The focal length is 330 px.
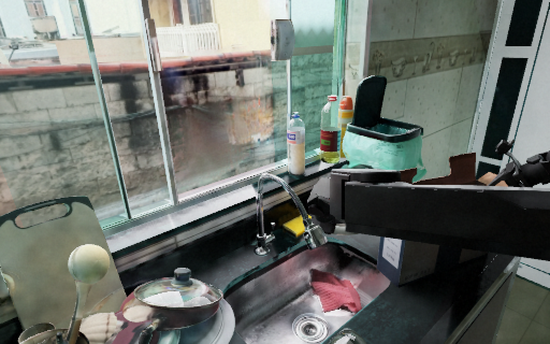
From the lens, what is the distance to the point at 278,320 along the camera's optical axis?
38.64 inches

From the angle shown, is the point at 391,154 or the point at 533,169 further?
the point at 391,154

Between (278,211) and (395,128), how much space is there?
1.789 ft

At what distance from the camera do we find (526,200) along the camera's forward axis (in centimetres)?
40.5

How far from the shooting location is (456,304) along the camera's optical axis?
2.602 ft

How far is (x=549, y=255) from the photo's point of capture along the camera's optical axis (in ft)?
1.30

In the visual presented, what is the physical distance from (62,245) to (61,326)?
171mm

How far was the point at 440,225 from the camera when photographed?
0.46m

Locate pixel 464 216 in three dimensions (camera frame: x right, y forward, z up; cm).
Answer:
(24.9, 44.1, -5.9)

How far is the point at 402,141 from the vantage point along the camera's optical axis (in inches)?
43.62

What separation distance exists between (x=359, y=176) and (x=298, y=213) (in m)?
0.68

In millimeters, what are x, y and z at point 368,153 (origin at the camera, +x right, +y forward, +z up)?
(325, 1158, 65)

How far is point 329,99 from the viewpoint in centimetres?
124.3

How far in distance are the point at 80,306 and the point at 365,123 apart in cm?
104.9

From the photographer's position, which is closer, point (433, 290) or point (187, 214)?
point (433, 290)

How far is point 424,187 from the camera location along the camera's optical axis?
474 mm

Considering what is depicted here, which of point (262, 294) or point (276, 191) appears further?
point (276, 191)
